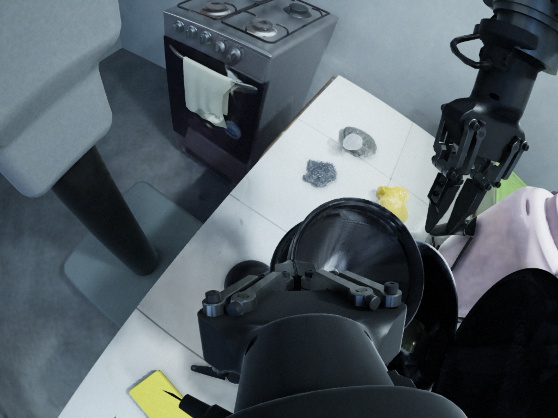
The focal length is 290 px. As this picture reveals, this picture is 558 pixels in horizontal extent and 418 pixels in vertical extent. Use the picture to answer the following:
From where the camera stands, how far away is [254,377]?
0.218ft

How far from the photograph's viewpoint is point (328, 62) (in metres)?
1.262

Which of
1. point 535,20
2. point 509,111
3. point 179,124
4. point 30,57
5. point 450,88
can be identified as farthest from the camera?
point 179,124

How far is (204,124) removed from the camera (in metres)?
1.236

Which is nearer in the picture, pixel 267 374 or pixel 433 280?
pixel 267 374

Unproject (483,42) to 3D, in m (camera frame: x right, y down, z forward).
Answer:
(0.164, -0.134, 0.160)

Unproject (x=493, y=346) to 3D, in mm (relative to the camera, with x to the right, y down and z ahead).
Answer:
(218, 140, 209)

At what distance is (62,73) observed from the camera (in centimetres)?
25.0

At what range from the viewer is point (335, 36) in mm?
1128

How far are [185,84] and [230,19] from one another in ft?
1.032

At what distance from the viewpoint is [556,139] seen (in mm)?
810

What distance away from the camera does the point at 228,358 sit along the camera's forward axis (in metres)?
0.101

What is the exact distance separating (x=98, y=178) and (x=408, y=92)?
4.101 feet

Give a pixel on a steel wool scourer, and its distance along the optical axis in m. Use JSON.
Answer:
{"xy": [322, 172], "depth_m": 0.666}

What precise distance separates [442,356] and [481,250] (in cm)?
29.8

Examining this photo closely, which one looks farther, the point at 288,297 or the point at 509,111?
the point at 509,111

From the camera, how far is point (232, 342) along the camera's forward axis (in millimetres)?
100

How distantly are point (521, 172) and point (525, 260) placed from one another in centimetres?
105.5
